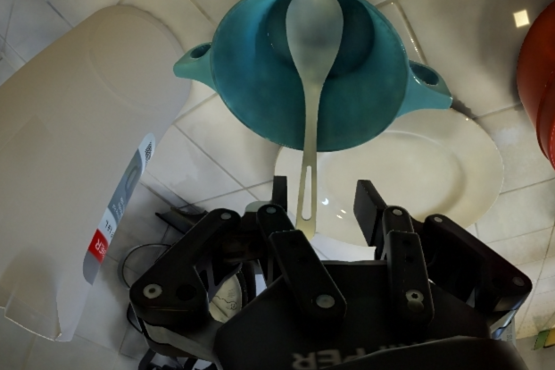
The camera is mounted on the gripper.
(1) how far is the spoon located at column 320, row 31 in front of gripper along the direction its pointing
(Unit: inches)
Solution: Approx. 1.0 in.
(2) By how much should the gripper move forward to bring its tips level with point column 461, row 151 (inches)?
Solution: Approx. 1.5 in.
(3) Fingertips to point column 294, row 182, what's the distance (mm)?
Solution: Approx. 104 mm.
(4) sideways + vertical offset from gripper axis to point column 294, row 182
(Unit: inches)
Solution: 0.4 in left; 1.5 in down.
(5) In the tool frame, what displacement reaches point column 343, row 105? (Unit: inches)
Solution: 0.7 in right; 1.8 in up; 1.1 in forward.
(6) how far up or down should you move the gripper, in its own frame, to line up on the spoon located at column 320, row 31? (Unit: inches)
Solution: 3.6 in up.
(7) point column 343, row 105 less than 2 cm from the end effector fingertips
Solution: Nope.
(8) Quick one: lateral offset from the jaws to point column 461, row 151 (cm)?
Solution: 11.8 cm right.
